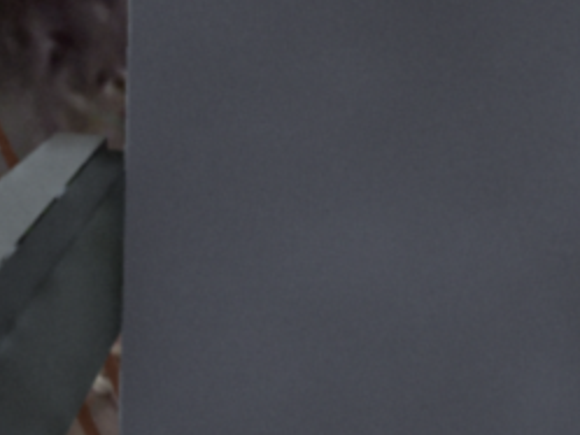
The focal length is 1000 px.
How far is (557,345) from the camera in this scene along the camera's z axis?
75mm

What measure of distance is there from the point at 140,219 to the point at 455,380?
27 mm

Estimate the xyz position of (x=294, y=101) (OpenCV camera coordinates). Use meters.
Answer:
(0.000, -0.009, 0.074)

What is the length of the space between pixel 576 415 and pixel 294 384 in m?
0.022

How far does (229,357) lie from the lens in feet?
0.255

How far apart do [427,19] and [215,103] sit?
0.017 meters

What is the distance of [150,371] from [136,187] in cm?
1.4

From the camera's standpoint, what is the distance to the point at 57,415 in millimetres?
64

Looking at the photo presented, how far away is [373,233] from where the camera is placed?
75 millimetres

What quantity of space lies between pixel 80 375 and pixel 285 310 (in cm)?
1.6

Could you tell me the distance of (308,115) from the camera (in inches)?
2.91

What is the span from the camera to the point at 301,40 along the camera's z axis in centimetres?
7.3

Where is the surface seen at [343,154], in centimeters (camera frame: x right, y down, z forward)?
(0.4, -0.5, 7.4)

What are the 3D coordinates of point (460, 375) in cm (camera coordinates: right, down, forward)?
(1.3, 1.2, 7.6)

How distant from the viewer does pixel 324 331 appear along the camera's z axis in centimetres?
7.7

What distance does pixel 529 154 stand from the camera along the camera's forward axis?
0.238 feet

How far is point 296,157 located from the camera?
75 millimetres
